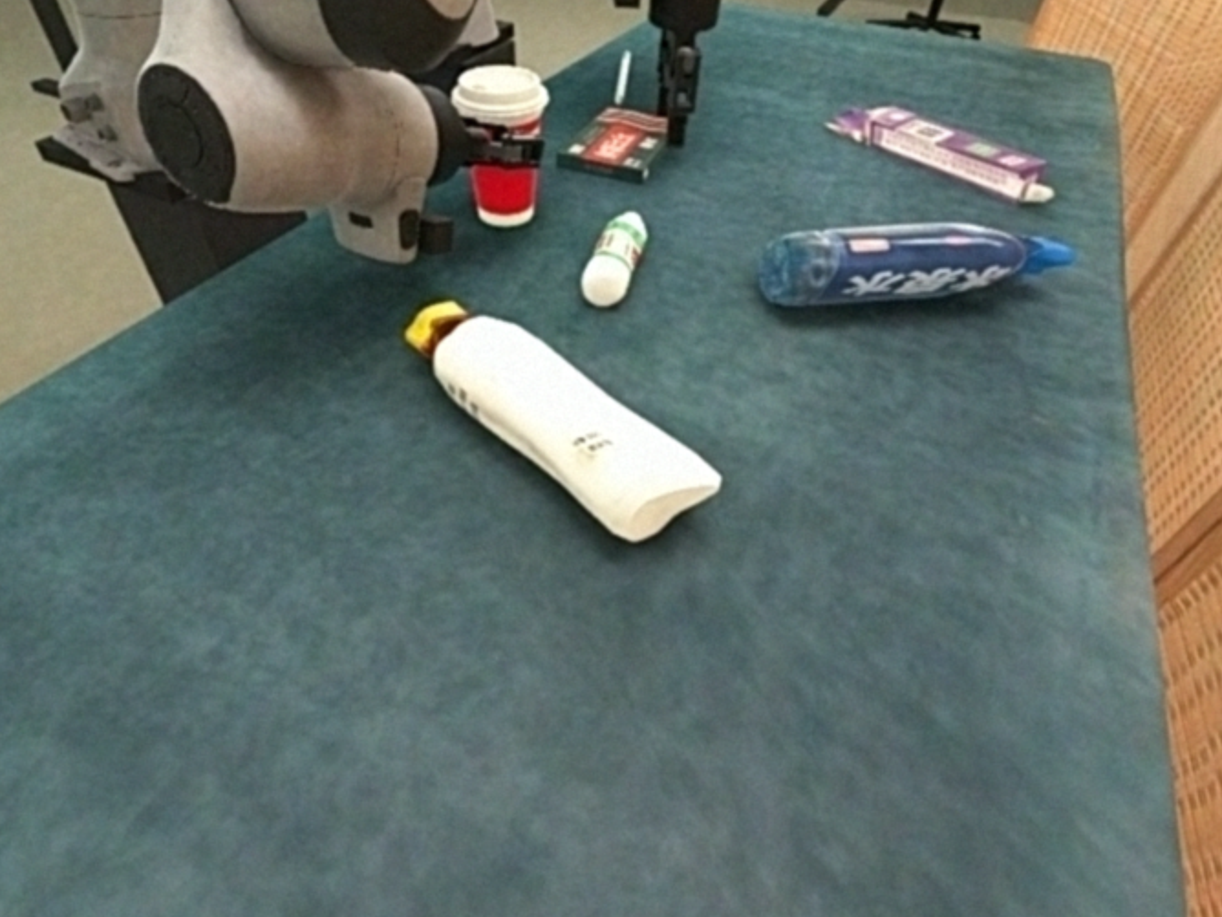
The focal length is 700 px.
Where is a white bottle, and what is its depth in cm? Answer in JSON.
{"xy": [535, 421], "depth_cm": 42.5}
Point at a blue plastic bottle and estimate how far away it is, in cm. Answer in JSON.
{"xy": [922, 249], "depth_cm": 55.6}
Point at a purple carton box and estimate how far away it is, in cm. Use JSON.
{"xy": [1008, 183], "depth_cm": 75.5}
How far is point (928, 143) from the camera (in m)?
0.807
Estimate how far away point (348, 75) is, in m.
0.447
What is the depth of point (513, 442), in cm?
44.5
